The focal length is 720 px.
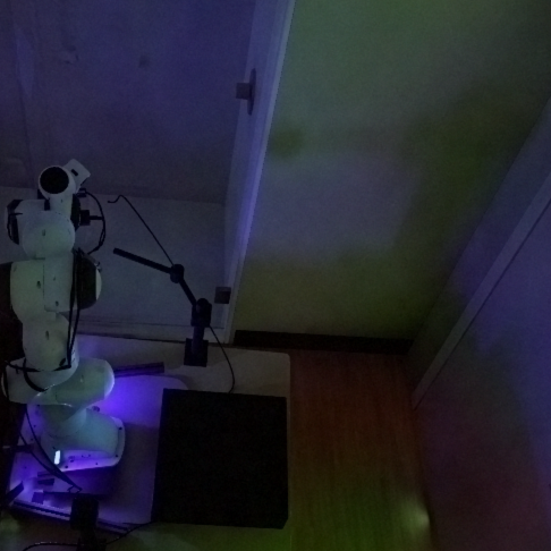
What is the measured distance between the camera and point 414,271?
280.8cm

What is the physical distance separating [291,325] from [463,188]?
3.223ft

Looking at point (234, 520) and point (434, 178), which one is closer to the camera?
point (234, 520)

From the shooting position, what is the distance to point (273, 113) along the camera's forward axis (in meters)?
2.166

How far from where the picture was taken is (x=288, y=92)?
2105mm

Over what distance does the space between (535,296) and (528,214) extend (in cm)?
25.3

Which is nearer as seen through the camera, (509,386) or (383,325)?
(509,386)

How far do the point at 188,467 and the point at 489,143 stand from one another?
1361 millimetres

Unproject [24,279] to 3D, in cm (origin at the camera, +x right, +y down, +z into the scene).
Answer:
(-49.7, 0.8, 140.8)

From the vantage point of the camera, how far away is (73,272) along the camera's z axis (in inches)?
55.83

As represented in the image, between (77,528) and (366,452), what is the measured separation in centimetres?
160.8

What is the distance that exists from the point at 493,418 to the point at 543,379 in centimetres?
34.2

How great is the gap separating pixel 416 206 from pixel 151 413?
1.155 meters

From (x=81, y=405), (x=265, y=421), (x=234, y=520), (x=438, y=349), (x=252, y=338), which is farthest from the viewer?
(x=252, y=338)

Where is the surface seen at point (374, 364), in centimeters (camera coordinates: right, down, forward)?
(44.1, 39.6, 321.5)

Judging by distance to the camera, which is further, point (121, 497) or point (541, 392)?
point (541, 392)

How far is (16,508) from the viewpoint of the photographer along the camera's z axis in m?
1.829

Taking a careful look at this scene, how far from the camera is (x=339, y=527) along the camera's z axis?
107.62 inches

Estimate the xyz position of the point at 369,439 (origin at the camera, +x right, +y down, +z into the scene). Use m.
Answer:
(0.385, 0.675, 2.982)

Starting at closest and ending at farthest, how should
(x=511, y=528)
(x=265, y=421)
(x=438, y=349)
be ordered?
(x=265, y=421) < (x=511, y=528) < (x=438, y=349)

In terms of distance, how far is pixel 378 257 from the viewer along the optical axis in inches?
107.58

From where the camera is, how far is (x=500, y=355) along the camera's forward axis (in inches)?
92.63

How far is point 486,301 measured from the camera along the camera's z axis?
8.143 feet
